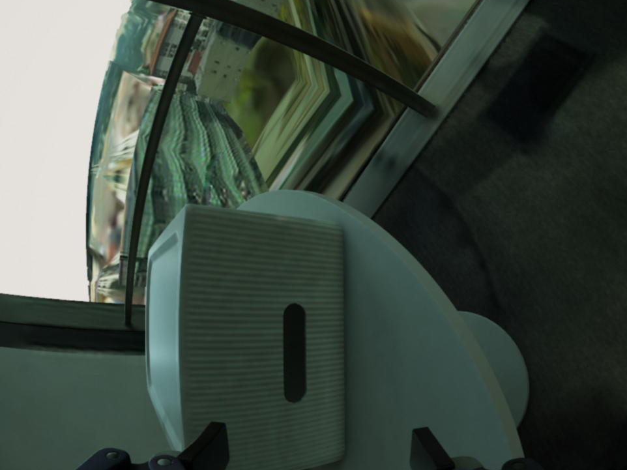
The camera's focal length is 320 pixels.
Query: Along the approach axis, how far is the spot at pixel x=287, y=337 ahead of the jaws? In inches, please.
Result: 11.1 inches
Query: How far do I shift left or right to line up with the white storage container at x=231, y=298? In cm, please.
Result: left by 8.2 centimeters
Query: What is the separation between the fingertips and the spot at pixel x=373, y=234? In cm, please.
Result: 20.7 centimeters
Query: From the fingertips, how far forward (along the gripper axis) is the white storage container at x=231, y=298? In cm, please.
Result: 12.1 centimeters
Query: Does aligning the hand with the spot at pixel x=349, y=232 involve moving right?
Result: yes
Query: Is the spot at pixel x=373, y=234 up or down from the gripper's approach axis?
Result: up
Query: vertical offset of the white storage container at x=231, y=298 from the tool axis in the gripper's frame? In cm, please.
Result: up by 6.2 centimeters
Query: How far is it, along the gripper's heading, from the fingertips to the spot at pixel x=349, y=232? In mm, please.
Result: 187 millimeters
